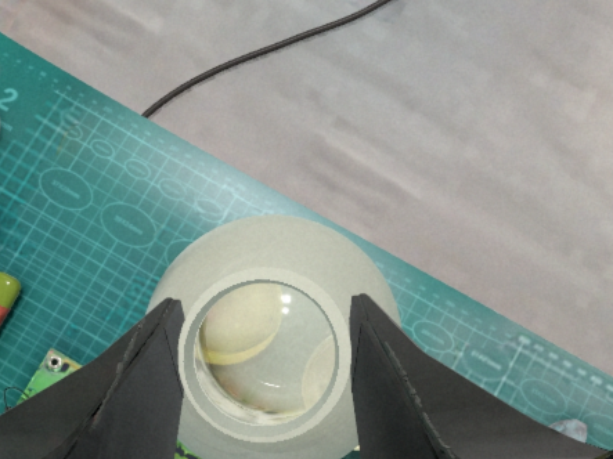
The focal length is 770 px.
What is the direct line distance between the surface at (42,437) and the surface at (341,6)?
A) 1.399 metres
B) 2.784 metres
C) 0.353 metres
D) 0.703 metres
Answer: D) 0.703 metres
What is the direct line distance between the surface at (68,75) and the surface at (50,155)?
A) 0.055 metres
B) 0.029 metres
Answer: A) 0.055 metres
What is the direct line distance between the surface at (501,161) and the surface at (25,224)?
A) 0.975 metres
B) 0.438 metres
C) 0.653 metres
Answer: B) 0.438 metres
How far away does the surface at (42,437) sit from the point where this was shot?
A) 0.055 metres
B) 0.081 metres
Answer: B) 0.081 metres
